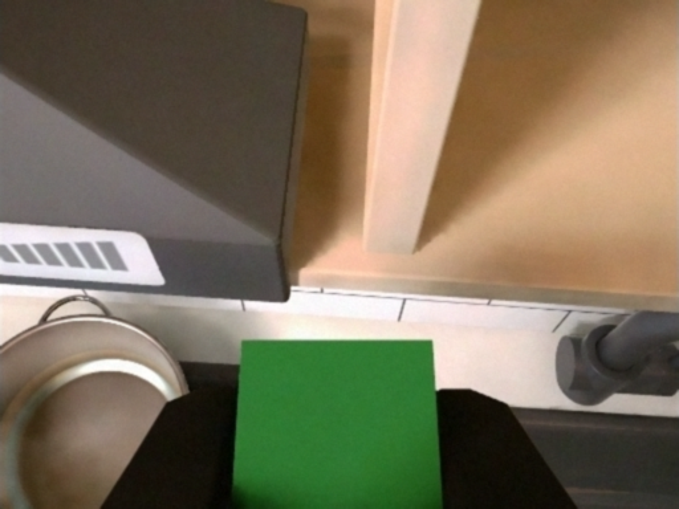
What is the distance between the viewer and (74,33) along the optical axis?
0.134 meters

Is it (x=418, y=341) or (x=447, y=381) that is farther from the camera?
(x=447, y=381)

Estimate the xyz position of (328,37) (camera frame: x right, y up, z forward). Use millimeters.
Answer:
(-3, 59, 184)

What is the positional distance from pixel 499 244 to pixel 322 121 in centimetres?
5.4

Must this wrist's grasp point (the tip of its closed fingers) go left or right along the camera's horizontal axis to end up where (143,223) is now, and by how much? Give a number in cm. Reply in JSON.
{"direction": "left", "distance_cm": 3.8}

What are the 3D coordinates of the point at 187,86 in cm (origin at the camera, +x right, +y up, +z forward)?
(-3.1, 3.5, 14.0)

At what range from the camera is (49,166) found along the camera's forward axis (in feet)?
0.422

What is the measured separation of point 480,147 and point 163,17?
80mm

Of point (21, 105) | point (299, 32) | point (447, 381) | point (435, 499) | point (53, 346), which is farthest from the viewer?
point (447, 381)

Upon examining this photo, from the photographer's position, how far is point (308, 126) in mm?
170

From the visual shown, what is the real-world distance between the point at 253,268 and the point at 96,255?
0.033 m

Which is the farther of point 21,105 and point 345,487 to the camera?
point 21,105

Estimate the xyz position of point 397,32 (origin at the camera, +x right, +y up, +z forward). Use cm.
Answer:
(0.8, 3.1, 9.6)

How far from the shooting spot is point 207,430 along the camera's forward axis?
0.092m

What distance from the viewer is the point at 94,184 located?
129 mm

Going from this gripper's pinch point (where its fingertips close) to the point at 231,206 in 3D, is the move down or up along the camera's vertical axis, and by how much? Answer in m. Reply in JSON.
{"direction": "up", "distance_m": 0.038}

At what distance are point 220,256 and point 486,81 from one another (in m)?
0.088

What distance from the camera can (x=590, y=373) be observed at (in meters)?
0.373

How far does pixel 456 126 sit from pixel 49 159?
0.315 ft

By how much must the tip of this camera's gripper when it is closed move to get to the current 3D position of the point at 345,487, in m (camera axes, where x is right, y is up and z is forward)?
(0.001, -0.001, -0.025)

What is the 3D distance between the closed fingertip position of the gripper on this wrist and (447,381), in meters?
0.315

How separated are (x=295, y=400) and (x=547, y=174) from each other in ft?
0.338

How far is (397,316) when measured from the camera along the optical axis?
42.3 cm

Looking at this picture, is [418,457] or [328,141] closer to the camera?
[418,457]

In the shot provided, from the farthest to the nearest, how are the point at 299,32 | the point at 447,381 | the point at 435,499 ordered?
the point at 447,381
the point at 299,32
the point at 435,499

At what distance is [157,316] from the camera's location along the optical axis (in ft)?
1.402

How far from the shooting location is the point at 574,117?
0.571 feet
